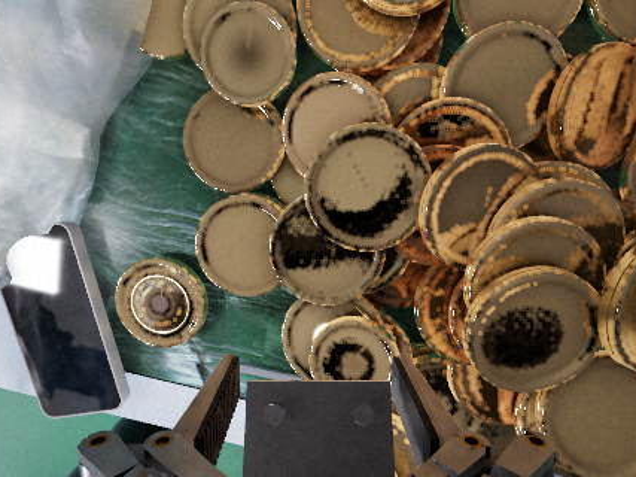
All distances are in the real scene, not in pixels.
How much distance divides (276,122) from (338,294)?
122 millimetres

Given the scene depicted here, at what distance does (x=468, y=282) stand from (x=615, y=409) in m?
0.115

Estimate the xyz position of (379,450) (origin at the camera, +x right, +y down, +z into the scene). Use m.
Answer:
(0.011, 0.038, 0.070)

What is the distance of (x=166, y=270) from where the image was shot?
29.8 cm

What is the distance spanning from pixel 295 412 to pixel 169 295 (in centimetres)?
25.7

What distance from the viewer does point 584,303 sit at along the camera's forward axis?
0.668 feet

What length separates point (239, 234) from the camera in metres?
0.273

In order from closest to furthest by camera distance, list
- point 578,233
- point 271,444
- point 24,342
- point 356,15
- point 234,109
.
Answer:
point 271,444
point 578,233
point 356,15
point 234,109
point 24,342

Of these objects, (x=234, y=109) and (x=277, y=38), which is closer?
(x=277, y=38)

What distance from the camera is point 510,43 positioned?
22.6 centimetres

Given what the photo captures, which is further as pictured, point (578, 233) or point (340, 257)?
point (340, 257)

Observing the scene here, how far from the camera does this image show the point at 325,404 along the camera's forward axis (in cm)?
7.2

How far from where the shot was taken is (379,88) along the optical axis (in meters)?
0.245

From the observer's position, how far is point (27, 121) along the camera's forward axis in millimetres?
254

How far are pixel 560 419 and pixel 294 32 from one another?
281 mm

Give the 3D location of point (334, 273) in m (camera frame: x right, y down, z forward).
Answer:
(0.010, 0.022, 0.248)

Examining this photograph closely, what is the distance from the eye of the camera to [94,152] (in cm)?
29.4
